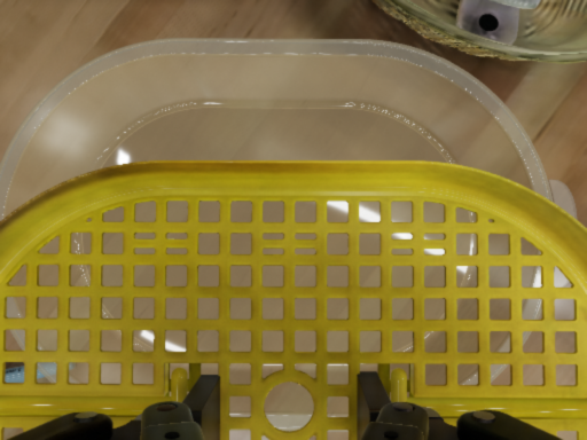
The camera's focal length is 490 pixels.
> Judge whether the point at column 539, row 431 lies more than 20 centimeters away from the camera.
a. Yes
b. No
b
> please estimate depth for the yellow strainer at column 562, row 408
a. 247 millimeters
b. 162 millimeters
b
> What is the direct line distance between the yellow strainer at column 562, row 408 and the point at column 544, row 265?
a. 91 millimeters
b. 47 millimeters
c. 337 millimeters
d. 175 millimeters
b
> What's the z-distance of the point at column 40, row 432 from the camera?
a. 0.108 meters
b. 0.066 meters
a
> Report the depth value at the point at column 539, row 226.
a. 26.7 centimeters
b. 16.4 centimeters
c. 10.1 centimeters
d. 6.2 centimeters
b
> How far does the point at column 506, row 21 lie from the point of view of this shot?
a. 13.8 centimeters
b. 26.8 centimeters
b
